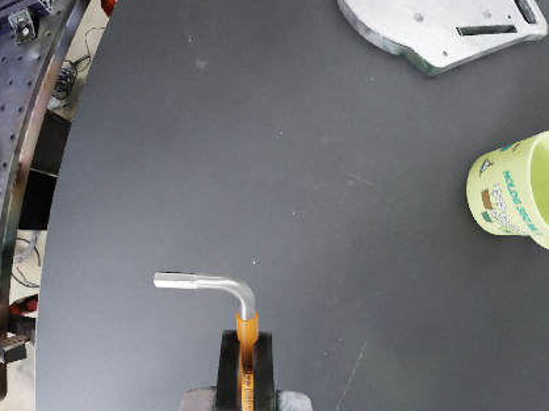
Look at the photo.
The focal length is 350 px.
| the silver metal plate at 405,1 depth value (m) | 0.30 |
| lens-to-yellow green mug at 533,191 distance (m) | 0.29 |
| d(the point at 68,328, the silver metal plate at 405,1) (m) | 0.48 |
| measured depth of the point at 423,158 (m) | 0.31 |
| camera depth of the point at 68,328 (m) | 0.29 |
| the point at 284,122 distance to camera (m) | 0.31 |
